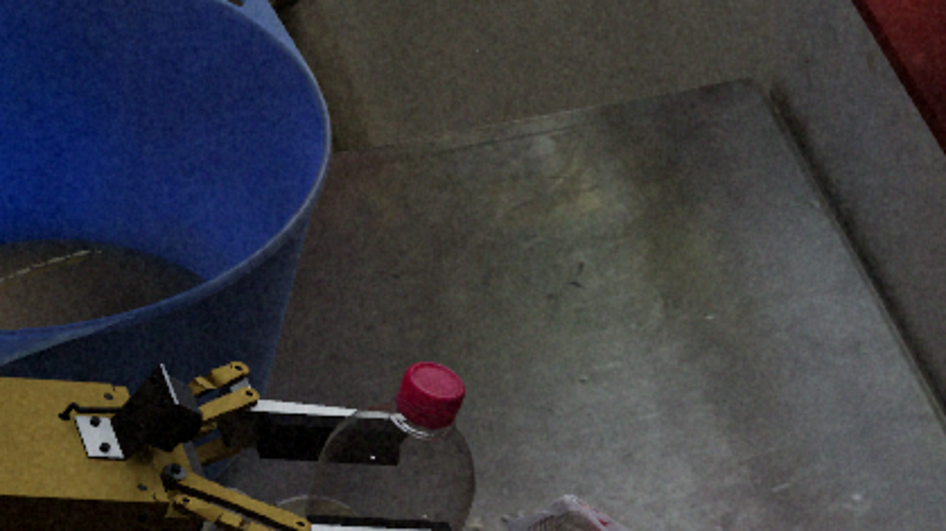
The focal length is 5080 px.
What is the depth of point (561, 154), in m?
2.825
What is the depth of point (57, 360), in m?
2.452
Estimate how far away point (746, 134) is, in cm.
284.1
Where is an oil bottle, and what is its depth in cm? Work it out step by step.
Location: (409, 439)
Endpoints: (388, 519), (405, 372)
Apparent size = sqrt((405 - 388)^2 + (519 - 372)^2) = 148 px
Physical size: about 6.5 cm
Distance = focal length * physical size / apparent size = 5080 * 6.5 / 148 = 223.1 cm
